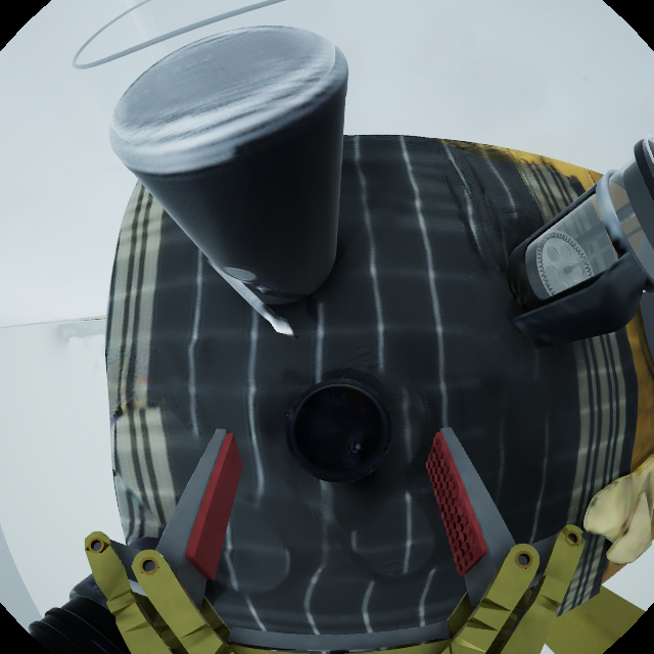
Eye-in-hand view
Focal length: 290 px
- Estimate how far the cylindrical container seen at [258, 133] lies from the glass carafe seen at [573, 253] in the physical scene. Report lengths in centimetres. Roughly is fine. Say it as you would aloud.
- seventeen centimetres
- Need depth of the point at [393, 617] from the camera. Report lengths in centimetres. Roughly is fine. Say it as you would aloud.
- fourteen centimetres
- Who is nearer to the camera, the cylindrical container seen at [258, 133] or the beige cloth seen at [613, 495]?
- the cylindrical container
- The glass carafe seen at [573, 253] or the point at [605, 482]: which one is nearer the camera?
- the glass carafe seen at [573, 253]
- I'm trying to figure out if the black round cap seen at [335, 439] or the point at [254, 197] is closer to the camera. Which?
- the point at [254, 197]
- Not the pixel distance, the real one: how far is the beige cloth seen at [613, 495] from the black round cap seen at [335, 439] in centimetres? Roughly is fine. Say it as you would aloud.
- twenty-seven centimetres
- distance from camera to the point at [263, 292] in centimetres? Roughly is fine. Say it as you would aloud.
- sixteen centimetres
